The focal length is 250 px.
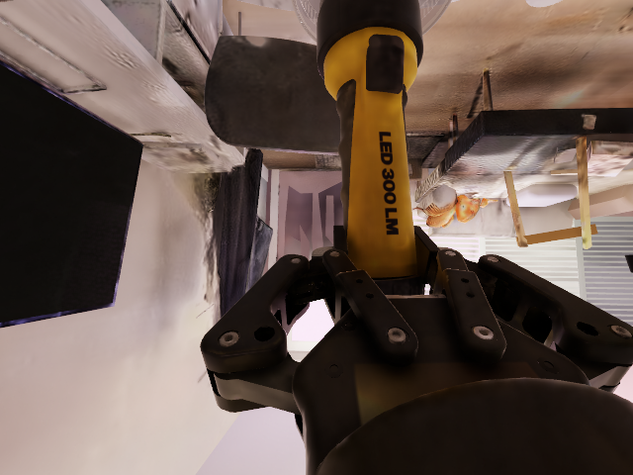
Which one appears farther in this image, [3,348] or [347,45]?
[3,348]

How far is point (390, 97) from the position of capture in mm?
138

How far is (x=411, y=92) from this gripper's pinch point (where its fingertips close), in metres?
1.763

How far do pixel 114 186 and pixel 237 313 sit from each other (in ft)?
3.375

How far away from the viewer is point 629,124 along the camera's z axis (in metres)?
1.119

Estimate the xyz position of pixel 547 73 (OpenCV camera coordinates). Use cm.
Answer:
(131.7, -92.4, 131.7)

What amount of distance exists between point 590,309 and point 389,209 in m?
0.089

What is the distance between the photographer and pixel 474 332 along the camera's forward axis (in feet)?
0.229

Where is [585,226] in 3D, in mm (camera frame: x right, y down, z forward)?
(1599, -64, 1352)

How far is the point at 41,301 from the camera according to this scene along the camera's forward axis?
0.726 metres

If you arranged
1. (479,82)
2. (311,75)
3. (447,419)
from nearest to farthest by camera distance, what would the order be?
(447,419)
(311,75)
(479,82)

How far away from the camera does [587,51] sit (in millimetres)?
1159

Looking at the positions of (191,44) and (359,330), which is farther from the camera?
(191,44)

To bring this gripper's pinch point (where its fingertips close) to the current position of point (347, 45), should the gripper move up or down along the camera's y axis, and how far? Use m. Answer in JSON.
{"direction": "up", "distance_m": 0.105}

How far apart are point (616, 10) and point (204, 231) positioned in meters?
2.377

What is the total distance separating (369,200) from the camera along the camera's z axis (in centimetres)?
13.9

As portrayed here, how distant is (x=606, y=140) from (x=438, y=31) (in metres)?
1.057

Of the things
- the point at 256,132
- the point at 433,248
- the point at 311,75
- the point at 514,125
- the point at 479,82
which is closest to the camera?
the point at 433,248

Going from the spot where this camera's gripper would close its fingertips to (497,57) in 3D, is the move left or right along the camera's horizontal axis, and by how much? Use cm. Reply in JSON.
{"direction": "right", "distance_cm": 91.5}

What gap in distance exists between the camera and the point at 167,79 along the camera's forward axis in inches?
28.86

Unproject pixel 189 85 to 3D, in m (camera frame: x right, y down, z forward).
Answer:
(-0.474, -0.580, 1.034)

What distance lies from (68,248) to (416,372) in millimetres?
998

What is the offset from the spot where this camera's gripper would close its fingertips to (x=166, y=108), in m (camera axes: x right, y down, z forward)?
(-0.487, -0.392, 0.661)

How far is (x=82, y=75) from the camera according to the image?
2.321ft

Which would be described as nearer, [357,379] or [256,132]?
[357,379]

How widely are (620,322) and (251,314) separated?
4.84 inches

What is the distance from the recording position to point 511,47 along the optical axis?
1175mm
